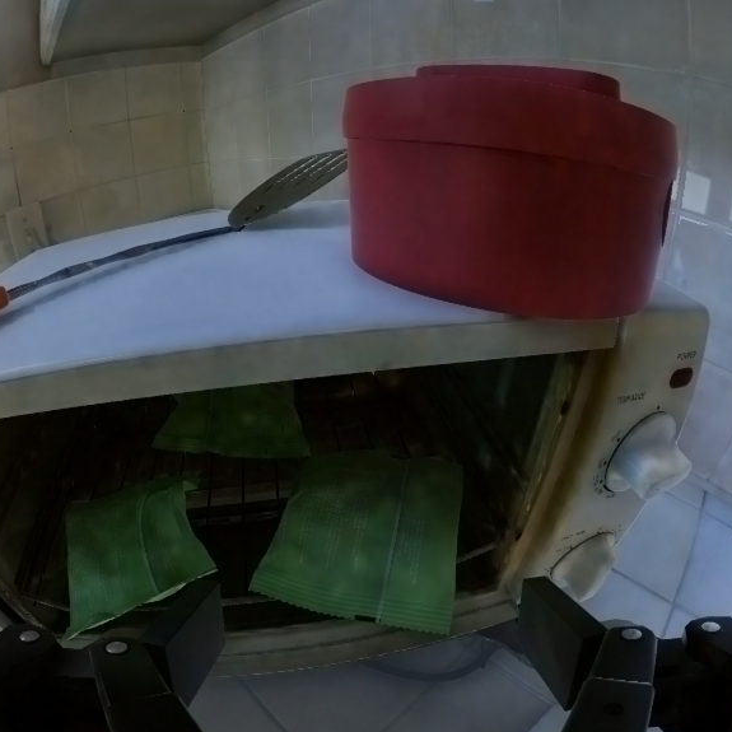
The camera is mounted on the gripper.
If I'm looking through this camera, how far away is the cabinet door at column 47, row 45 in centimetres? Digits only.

34.6

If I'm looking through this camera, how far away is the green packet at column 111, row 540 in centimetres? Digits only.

16.2

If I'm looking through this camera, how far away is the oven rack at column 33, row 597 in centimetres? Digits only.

13.9

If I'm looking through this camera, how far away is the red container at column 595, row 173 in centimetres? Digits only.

8.2

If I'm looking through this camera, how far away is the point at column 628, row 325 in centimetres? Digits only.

11.6

